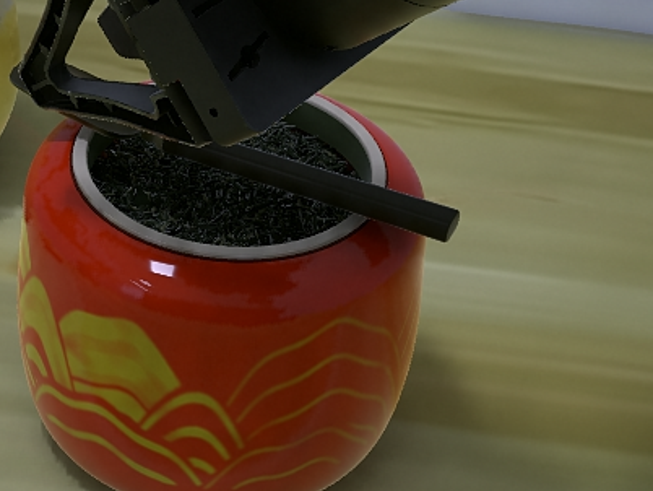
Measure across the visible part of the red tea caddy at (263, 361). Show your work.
Real size ≈ 12.2 cm
Edges: (18, 280), (396, 406)
Size in the image = √((396 - 18)² + (406 - 280)²) = 398 px
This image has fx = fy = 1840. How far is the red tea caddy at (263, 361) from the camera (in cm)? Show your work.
Depth = focal length · real size / size in the image = 1840 · 12.2 / 398 = 56.4 cm
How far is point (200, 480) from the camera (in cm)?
55.7
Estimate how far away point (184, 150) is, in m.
0.55
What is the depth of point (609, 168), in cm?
74.8
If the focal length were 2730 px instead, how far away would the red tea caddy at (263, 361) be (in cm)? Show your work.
Depth = focal length · real size / size in the image = 2730 · 12.2 / 398 = 83.7 cm
